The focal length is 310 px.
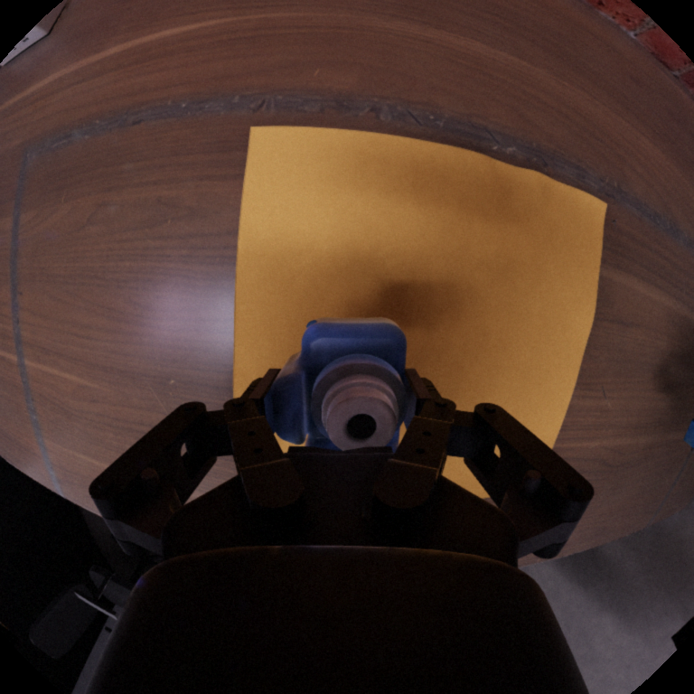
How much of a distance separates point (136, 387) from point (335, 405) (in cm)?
21.8

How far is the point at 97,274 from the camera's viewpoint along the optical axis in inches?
7.96

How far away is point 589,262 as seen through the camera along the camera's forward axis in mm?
202

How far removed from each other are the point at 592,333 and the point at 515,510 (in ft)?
0.801

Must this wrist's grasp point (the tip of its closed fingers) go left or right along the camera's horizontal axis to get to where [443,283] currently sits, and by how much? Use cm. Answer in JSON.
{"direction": "right", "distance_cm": 7.1}

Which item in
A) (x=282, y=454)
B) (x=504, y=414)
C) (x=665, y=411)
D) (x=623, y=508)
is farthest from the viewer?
(x=623, y=508)

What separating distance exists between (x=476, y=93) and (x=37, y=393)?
54.0 centimetres

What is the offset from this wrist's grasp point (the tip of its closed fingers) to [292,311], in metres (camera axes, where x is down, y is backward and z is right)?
(-0.046, -0.059, -0.036)

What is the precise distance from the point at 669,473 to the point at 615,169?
503 mm

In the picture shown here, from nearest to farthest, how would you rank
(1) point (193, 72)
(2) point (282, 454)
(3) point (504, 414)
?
(2) point (282, 454), (3) point (504, 414), (1) point (193, 72)

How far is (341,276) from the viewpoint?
0.207m

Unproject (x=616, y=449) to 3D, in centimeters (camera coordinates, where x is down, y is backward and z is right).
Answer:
(12.5, -26.1, 33.0)

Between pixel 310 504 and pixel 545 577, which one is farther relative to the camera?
pixel 545 577

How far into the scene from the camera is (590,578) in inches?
21.97

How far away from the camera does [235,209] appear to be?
0.635 feet

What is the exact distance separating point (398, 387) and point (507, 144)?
0.677ft

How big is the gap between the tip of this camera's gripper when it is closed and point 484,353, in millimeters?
130

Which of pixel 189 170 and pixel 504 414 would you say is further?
pixel 189 170

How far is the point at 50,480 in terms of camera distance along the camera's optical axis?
0.901 feet

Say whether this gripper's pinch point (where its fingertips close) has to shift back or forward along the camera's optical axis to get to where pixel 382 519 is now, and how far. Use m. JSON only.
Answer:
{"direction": "back", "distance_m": 0.098}

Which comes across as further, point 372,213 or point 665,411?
point 665,411

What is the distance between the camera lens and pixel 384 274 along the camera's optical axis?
0.207 metres

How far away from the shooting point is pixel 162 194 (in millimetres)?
188

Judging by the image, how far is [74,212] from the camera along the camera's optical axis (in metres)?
0.185

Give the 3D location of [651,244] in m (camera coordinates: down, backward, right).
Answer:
(-0.106, -0.195, 0.316)

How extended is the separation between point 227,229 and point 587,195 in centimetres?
29.4

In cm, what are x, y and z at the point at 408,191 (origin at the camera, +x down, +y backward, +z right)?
(-10.7, -19.1, 4.3)
